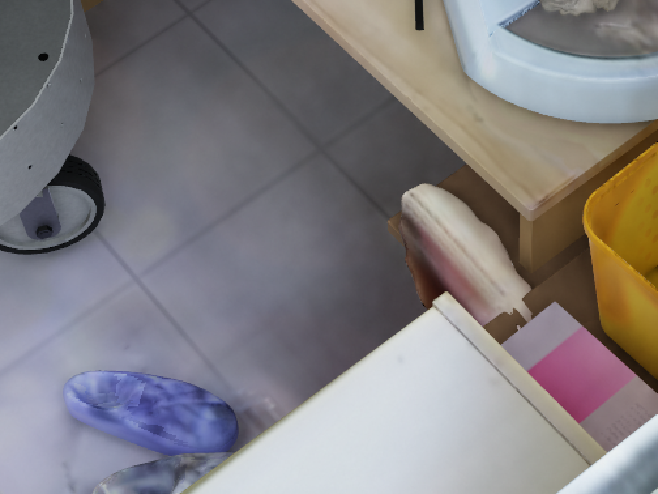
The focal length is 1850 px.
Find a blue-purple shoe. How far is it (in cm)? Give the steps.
Location: (94, 401)
Edges: (66, 382), (237, 439)
Size in the image = sqrt((237 - 66)^2 + (439 - 382)^2) = 180 px
Actual size: about 21.8 cm
Depth = focal length * actual size / size in the image = 1850 * 21.8 / 180 = 224.1 cm
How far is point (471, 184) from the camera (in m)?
1.681
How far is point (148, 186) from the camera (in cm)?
243.6
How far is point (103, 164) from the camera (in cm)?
246.7
